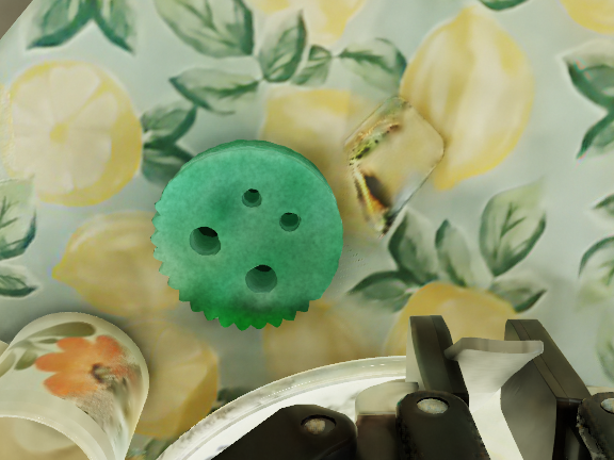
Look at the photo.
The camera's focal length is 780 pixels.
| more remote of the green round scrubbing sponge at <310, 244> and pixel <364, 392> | The green round scrubbing sponge at <310, 244>. |
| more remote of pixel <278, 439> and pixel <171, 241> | Pixel <171, 241>. |
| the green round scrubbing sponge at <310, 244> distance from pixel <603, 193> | 159 mm. |
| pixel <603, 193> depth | 408 mm. |
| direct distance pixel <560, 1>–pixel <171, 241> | 221 mm. |
